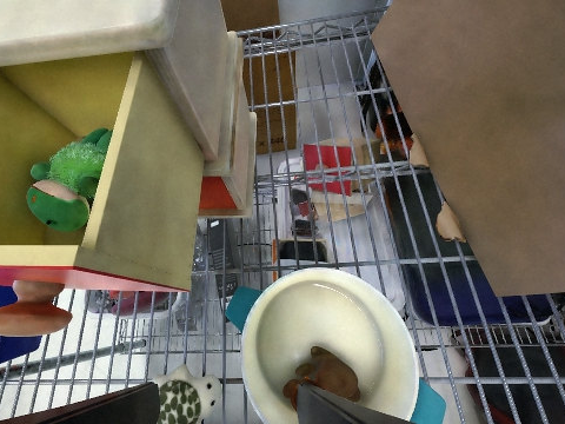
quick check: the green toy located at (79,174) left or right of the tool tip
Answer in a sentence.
Relative to the end effector, the green toy located at (79,174) falls on the left.
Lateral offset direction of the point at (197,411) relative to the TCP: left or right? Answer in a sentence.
The lateral correction needed for the point at (197,411) is to the left.
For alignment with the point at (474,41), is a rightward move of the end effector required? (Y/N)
Y
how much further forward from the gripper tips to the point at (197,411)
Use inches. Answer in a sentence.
Along the gripper's pointing direction, the point at (197,411) lies ahead of the fingertips by 4.0 inches.
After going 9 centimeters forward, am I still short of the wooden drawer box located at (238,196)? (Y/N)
Y
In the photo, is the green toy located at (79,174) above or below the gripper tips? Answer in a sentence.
The green toy located at (79,174) appears above the gripper tips in the photo.
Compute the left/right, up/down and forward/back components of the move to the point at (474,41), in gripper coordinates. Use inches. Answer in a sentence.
Go 8.6 inches to the right, 6.8 inches up and 8.1 inches forward.
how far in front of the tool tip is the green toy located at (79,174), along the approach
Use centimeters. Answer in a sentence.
Depth-wise, along the approach, the green toy located at (79,174) lies in front of the fingers by 9.7 centimeters.
